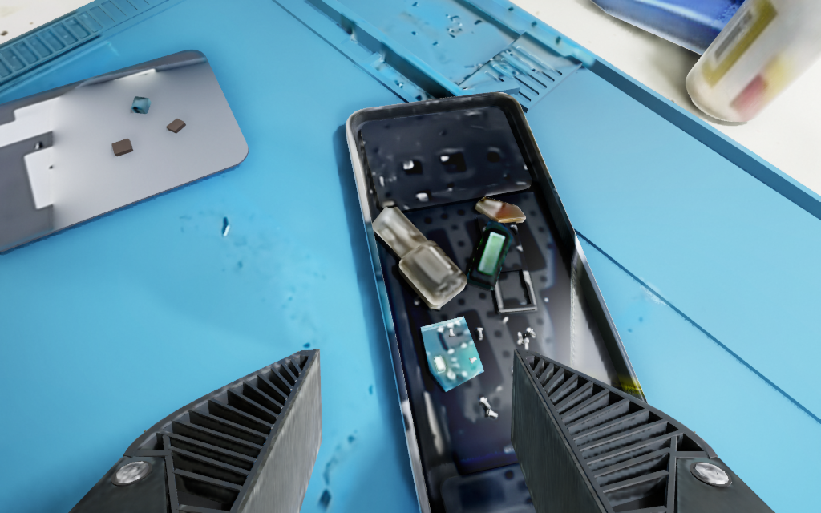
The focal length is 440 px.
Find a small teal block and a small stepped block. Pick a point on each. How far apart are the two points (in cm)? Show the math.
Small teal block: at (452, 361), depth ≈ 14.7 cm
Small stepped block: at (418, 268), depth ≈ 15.7 cm
Difference in the image plane ≈ 3.3 cm
Depth difference = 15.7 − 14.7 = 1.0 cm
Distance = √(difference in the image plane² + depth difference²) = √(3.3² + 1.0²) = 3.4 cm
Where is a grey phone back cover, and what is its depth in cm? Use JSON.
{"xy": [61, 151], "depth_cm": 17.7}
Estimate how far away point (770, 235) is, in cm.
18.0
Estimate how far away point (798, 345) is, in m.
0.160
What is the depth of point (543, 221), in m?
0.175
